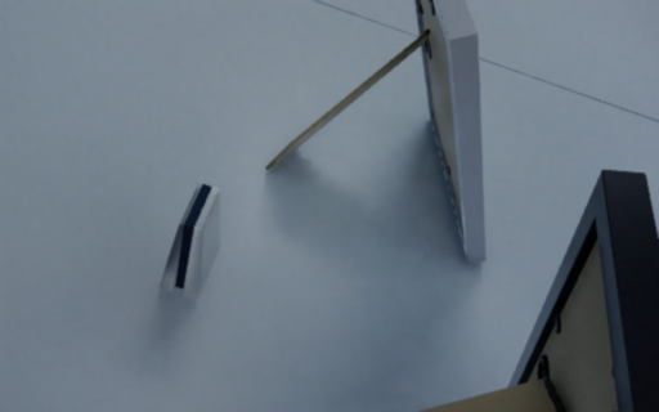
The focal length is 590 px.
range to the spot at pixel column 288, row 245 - 15 inches
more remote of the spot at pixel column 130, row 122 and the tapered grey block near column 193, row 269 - The spot at pixel column 130, row 122
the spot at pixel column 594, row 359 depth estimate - 7 inches
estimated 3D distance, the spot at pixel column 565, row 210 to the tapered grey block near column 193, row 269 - 12 inches
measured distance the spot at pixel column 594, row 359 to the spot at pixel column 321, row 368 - 7 inches
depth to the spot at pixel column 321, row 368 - 13 inches
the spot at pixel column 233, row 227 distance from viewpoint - 15 inches
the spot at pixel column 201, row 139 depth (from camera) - 17 inches
